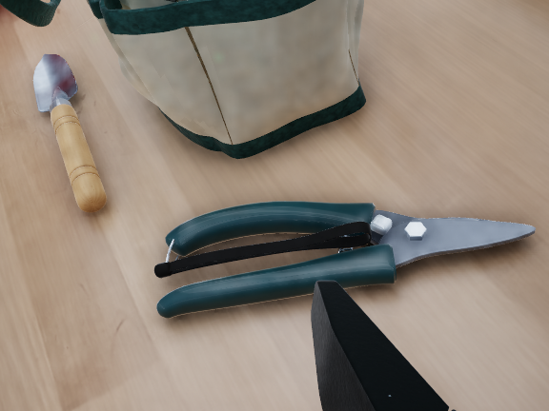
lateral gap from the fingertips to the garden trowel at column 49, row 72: left 0.086 m
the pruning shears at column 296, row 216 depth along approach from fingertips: 0.154 m
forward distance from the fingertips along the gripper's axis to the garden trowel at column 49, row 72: 0.337 m
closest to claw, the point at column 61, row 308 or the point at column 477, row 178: the point at column 61, row 308
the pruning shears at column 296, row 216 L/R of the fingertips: right
